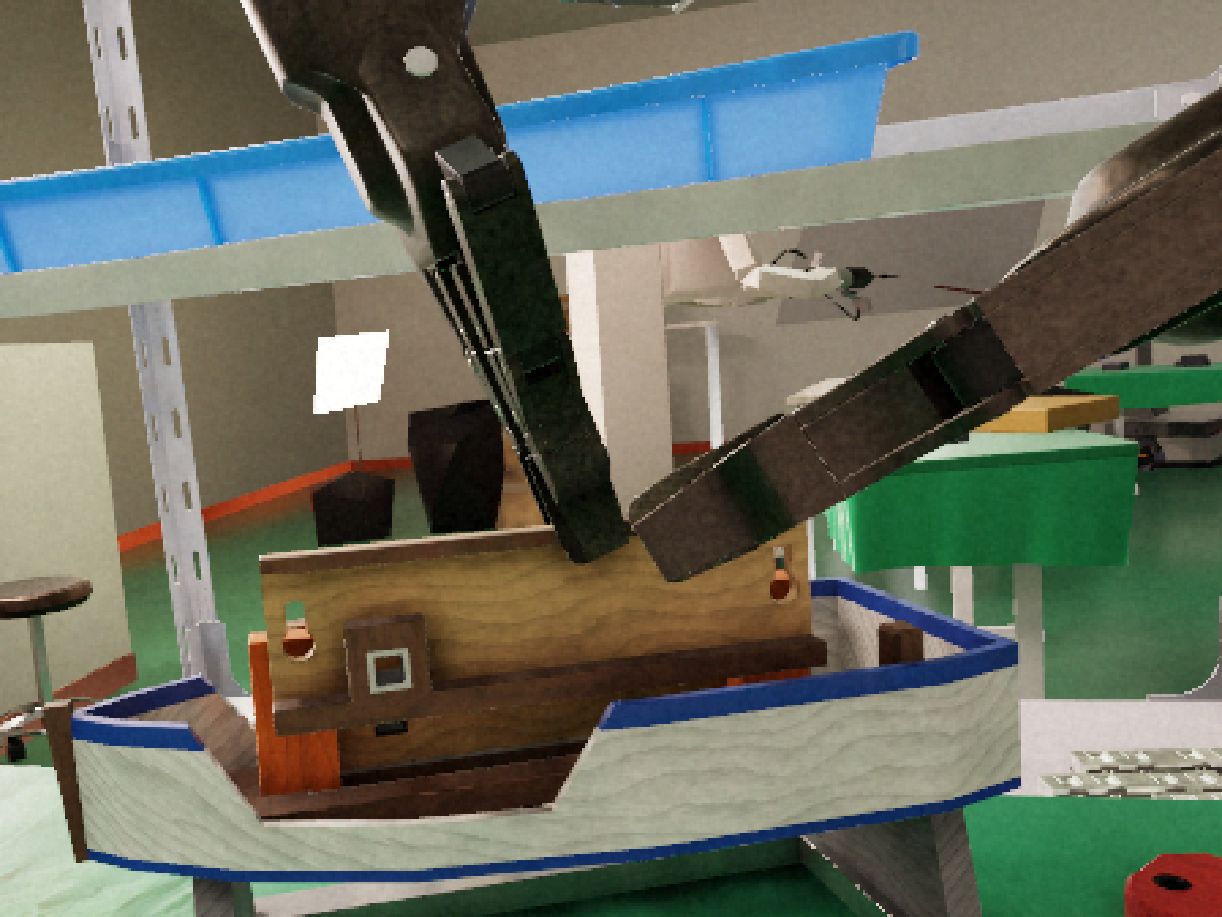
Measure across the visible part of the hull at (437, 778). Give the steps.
True size ≈ 30.3 cm
Opposite edges: (57, 778), (1020, 778)
Size in the image = 1020 - 57 = 963 px
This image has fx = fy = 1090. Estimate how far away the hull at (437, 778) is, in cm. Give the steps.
Depth = focal length · true size / size in the image = 1090 · 30.3 / 963 = 34.3 cm
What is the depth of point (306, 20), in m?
0.286
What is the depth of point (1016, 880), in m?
0.420
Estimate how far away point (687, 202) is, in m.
0.494
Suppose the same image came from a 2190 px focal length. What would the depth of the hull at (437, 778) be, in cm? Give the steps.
Depth = focal length · true size / size in the image = 2190 · 30.3 / 963 = 68.9 cm
